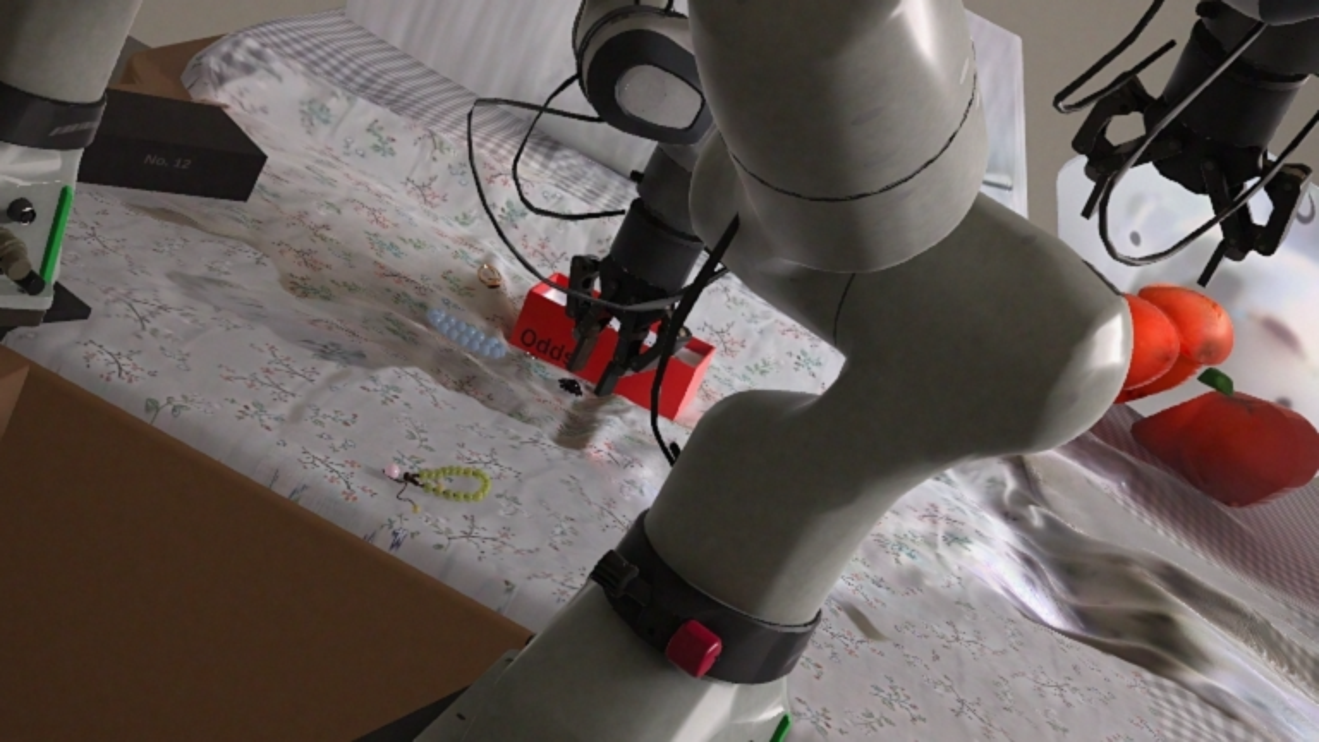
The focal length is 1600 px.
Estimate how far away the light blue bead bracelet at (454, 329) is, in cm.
147.0
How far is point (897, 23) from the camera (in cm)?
57.1
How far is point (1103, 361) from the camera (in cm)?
76.6
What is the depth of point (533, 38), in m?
2.184
